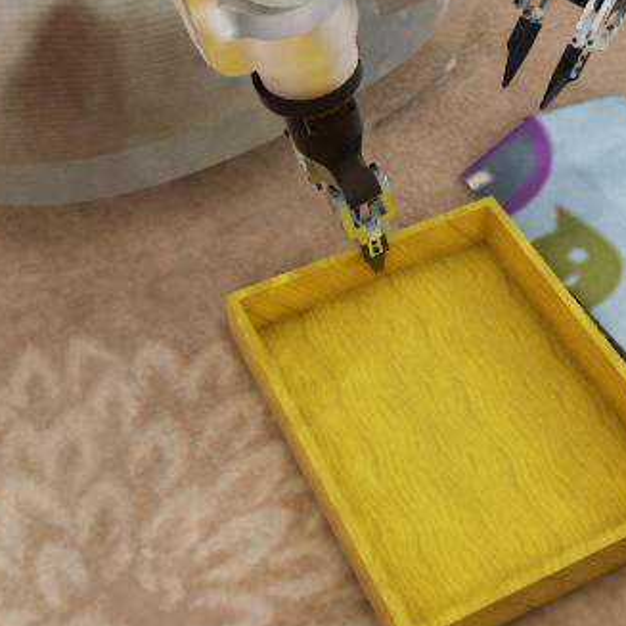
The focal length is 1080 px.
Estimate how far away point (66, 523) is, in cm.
71.5
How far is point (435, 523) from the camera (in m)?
0.707
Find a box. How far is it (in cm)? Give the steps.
Pixel: (389, 414)
Edges: (311, 488), (604, 337)
Size in the image = √((604 − 311)² + (488 − 337)²) = 330 px
Physical size ≈ 23.0 cm
Depth = focal length × physical size ÷ size in the image = 1080 × 23.0 ÷ 330 = 75.3 cm
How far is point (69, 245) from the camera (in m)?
0.874
